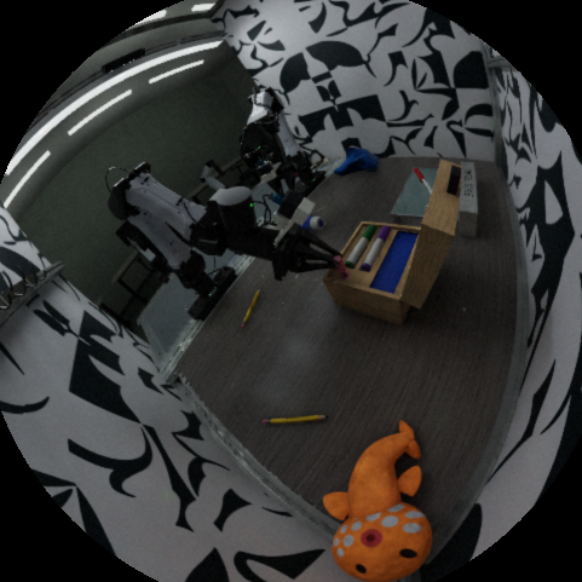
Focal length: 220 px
Input: i need the depth for the purple-capped marker at pixel (380,242)
Output: 37.3 centimeters.
Input: The spot at pixel (476,333) is how far from the camera?
Output: 25.8 centimeters.
Input: From where the camera is, is the green marker at pixel (350,265) the more distant one compared to the wooden chest at pixel (404,278)?
Output: Yes.
Input: how far away is the spot at pixel (476,333) from the wooden chest at pixel (404,278)
Output: 15.8 centimeters.
Input: I want to know how far the spot at pixel (358,401) is from the camera.
Output: 29.6 centimeters.
